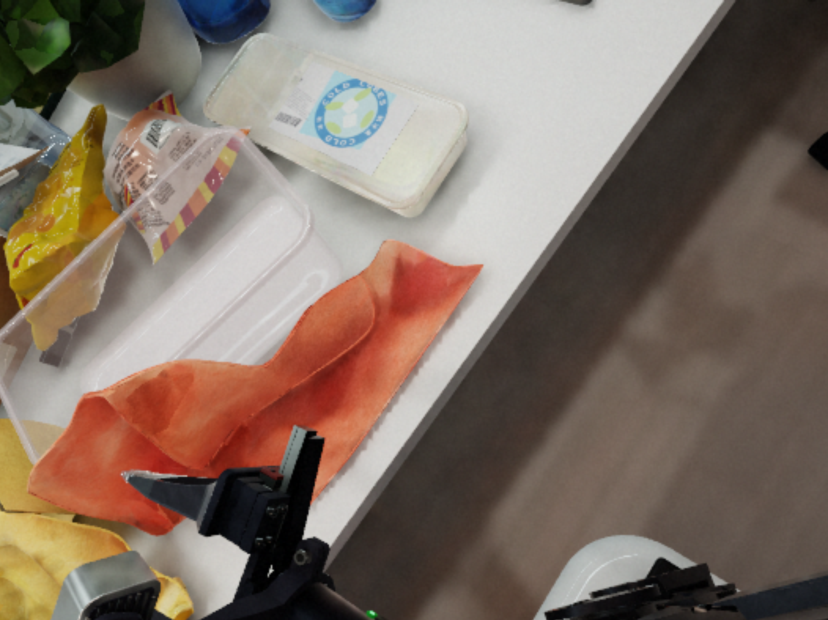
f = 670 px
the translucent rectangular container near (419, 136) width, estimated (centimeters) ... 10.1
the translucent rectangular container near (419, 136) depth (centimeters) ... 53.0
